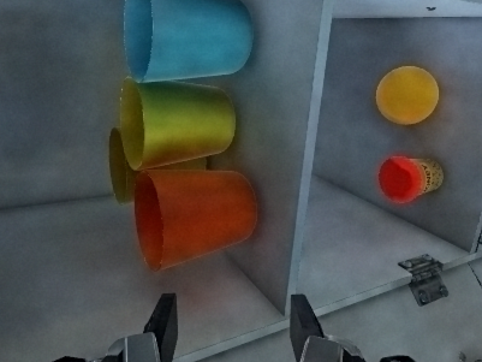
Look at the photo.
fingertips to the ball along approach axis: 23.7 cm
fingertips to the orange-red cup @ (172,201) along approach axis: 9.6 cm
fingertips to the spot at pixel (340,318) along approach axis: 13.2 cm
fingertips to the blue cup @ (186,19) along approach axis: 10.5 cm
